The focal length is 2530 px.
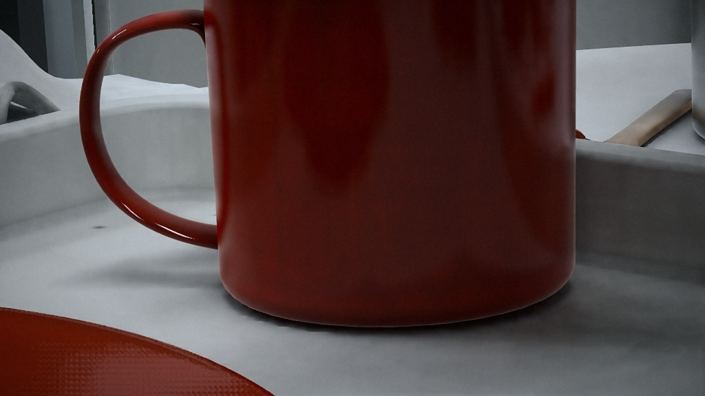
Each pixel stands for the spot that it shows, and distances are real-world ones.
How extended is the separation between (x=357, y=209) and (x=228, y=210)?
1.39 inches

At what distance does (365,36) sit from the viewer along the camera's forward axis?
50.8cm

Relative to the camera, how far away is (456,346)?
513mm

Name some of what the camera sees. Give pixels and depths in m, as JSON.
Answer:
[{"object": "wooden spoon", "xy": [637, 128], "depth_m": 0.719}, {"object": "red mug", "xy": [474, 137], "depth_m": 0.516}]

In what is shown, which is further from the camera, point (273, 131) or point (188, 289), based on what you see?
point (188, 289)

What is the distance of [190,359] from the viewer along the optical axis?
42.5cm

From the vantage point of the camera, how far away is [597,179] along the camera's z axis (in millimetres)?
573

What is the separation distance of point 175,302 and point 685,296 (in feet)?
0.364

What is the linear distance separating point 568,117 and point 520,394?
0.080m

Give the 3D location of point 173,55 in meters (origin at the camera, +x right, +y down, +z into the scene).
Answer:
(-0.138, -0.110, 1.938)

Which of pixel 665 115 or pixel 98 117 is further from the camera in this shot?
pixel 665 115

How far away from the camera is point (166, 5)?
6.320 ft

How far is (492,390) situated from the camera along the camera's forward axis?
484mm

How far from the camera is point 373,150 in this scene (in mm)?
513

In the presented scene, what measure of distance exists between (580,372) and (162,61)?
145.7 centimetres

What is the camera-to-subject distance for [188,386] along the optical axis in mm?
417

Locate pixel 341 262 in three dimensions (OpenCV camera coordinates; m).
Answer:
(-0.002, 0.013, 0.521)
